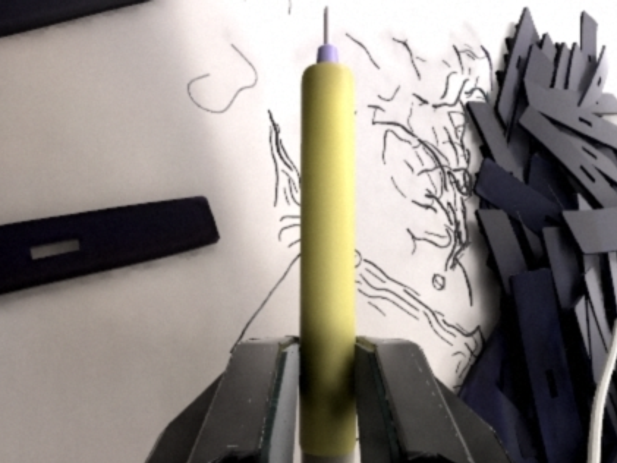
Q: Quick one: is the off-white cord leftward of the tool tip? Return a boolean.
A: False
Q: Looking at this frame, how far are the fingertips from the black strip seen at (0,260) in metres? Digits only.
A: 0.089
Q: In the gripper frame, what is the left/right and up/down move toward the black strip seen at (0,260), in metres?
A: left: 0.085 / up: 0.014
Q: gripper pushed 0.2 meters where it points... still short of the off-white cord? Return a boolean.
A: False
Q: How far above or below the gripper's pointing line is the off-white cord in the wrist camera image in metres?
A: down: 0.046
